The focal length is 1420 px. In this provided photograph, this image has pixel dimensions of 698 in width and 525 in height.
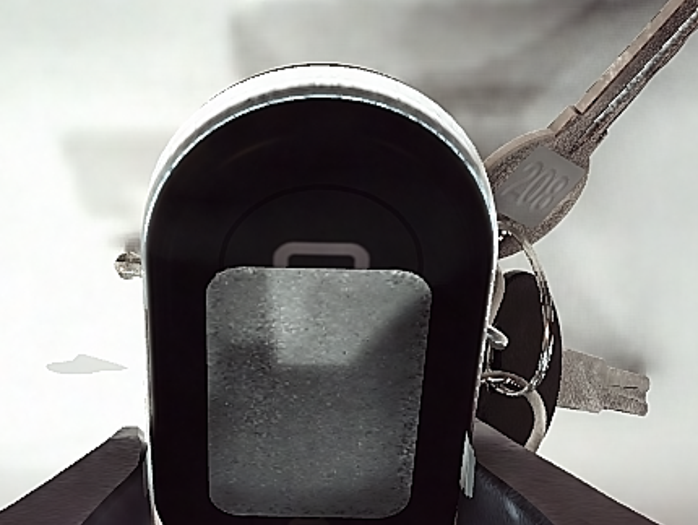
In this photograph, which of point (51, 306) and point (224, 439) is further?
point (51, 306)

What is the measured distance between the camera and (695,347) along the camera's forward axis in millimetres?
244

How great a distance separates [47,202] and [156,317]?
90 millimetres

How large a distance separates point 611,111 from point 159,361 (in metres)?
0.075

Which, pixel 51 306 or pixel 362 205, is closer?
pixel 362 205

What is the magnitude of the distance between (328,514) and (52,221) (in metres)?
0.092

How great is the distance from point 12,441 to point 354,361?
6.04 inches

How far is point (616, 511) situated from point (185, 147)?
53 mm

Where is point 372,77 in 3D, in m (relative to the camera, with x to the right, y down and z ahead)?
(0.002, -0.017, 0.133)

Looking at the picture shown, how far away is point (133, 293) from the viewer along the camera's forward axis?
0.794ft

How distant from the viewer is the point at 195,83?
0.204 m

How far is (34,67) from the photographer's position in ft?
0.668

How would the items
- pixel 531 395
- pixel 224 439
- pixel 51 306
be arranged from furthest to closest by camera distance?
1. pixel 51 306
2. pixel 531 395
3. pixel 224 439

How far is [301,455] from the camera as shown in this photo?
15.2 cm

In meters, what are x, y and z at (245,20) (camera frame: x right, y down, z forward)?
(-0.014, -0.034, 0.195)

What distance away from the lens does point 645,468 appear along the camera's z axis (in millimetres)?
273

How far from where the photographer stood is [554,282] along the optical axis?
233mm

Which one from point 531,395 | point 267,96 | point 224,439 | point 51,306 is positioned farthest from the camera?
point 51,306

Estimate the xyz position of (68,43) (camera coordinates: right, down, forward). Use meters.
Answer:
(-0.040, -0.031, 0.200)

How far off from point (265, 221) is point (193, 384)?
0.074 ft

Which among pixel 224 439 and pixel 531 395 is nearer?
pixel 224 439

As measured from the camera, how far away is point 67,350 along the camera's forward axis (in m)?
0.255

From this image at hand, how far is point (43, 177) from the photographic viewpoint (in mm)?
221
